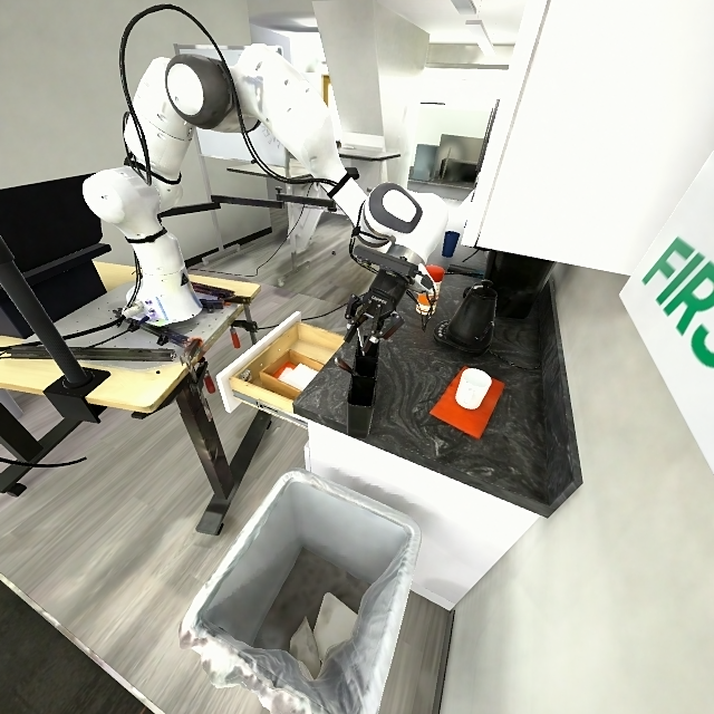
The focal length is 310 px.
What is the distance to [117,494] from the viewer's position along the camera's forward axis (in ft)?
4.656

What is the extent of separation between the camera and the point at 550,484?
63.7 cm

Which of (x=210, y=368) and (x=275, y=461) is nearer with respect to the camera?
(x=275, y=461)

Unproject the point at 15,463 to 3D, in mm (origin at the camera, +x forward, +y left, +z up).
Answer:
(1017, 1135, -354)

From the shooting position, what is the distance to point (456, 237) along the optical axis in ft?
5.225

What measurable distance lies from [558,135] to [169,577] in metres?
1.682

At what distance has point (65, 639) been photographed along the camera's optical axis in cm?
103.5

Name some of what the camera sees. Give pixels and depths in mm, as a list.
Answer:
- white mug (471, 380): 822 mm
- black utensil holder (363, 388): 737 mm
- trash bin (273, 608): 924 mm
- orange-red mat (480, 416): 781 mm
- black electric kettle (473, 322): 922 mm
- wooden box (276, 386): 990 mm

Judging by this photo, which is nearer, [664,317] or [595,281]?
[664,317]

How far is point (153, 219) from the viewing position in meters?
0.748

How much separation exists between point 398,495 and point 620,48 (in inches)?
35.28

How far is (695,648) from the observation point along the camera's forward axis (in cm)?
27.7

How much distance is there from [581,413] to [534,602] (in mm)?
374

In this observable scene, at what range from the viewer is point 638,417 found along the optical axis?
45.6 centimetres

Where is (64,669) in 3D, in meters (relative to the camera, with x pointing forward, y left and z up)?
(0.981, 0.937, -1.002)

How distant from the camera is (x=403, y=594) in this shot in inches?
24.31

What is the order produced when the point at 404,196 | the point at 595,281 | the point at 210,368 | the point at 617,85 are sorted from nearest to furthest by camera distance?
the point at 617,85 < the point at 404,196 < the point at 595,281 < the point at 210,368

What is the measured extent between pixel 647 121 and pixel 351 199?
1.684 ft
